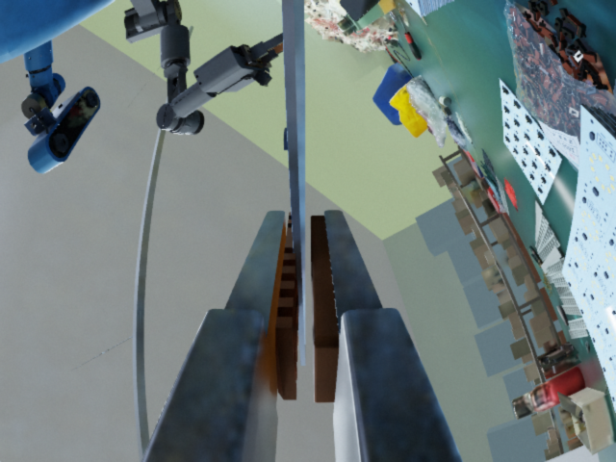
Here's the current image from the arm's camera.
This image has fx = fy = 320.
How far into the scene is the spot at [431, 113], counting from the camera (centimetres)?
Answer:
124.9 centimetres
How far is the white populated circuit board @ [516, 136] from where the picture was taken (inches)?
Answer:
19.2 inches
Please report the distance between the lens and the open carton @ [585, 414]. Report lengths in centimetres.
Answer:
42.4 centimetres
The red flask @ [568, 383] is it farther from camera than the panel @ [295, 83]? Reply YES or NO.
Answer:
YES
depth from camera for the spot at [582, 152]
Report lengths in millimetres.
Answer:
118 millimetres
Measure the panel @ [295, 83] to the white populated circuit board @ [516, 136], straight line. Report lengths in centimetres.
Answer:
61.9 centimetres
